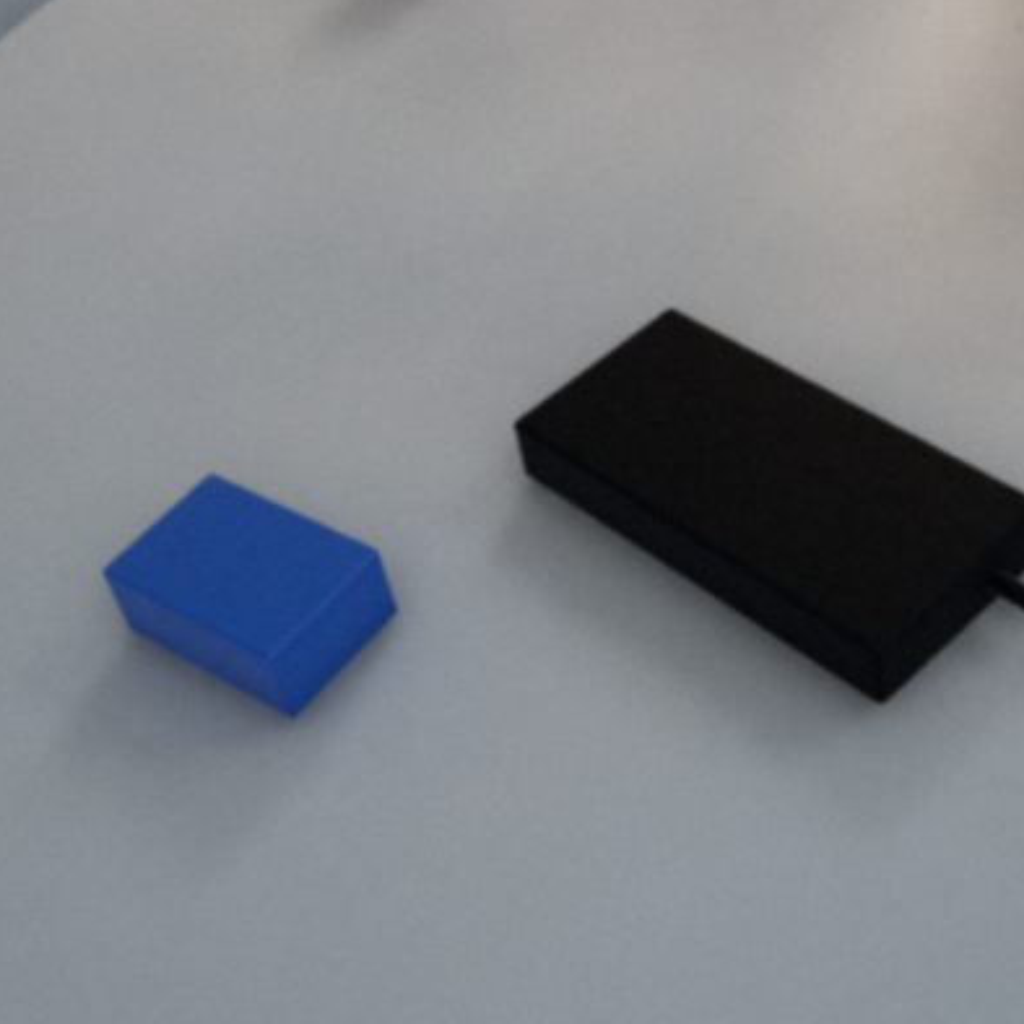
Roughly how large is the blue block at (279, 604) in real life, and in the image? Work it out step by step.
Physical size ≈ 9.6 cm
Opposite edges: (145, 530), (360, 649)
Size in pixels = √((360 - 145)² + (649 - 530)²) = 246 px
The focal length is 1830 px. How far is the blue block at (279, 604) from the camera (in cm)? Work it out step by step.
Distance = focal length · physical size / size in pixels = 1830 · 9.6 / 246 = 71.4 cm
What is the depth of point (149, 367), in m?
0.832
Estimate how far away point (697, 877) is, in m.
0.585
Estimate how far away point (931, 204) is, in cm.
83.0
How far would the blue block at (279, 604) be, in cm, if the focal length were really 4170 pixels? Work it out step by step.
Distance = focal length · physical size / size in pixels = 4170 · 9.6 / 246 = 162.7 cm
